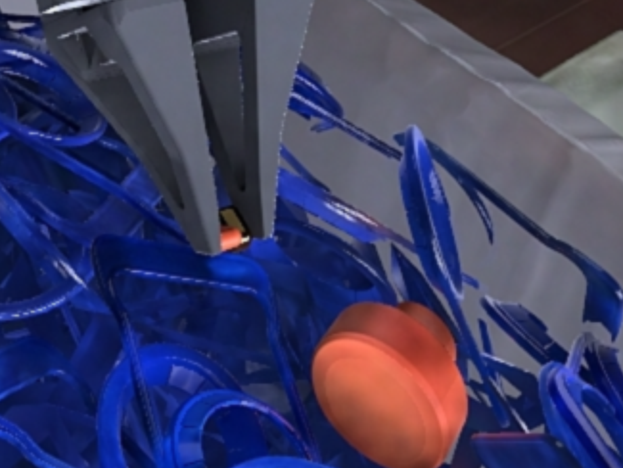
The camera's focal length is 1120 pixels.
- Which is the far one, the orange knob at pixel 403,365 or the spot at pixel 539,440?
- the orange knob at pixel 403,365
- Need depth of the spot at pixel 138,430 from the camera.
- 39.7 centimeters
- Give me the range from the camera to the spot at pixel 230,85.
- 34.3 centimeters
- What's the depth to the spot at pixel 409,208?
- 35.5 centimeters
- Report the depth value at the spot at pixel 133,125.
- 32.8 centimeters
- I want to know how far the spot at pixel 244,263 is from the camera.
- 39.4 centimeters
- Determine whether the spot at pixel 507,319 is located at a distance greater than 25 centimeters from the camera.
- yes
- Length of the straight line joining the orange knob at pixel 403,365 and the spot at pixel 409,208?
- 5.0 centimeters
